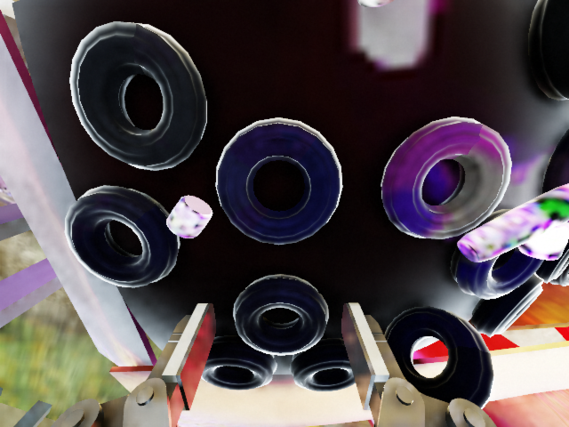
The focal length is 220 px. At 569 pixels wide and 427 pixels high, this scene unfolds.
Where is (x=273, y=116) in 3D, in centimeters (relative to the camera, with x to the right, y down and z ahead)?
(-0.5, -4.2, 9.2)

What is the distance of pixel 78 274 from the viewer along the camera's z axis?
182 mm

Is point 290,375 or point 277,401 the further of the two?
point 277,401

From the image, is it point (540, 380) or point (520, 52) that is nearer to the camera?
point (520, 52)

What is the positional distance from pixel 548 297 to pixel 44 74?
0.427 meters

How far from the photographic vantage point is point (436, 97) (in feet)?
0.297

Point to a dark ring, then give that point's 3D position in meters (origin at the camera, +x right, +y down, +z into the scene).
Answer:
[284, 286], at (0.000, 0.036, 0.107)

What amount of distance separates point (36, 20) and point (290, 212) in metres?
0.132

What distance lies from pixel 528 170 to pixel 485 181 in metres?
0.043

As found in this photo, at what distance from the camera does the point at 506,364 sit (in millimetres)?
194

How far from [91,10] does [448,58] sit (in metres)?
0.143

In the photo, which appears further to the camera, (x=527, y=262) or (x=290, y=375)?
(x=290, y=375)

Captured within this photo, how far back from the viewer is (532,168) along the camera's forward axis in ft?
0.353

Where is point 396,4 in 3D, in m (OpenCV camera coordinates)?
(0.042, -0.078, 0.081)

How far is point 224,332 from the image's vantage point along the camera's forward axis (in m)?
0.137

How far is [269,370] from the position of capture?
5.11 inches

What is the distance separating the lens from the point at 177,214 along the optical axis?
2.83 inches

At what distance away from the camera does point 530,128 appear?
0.100m
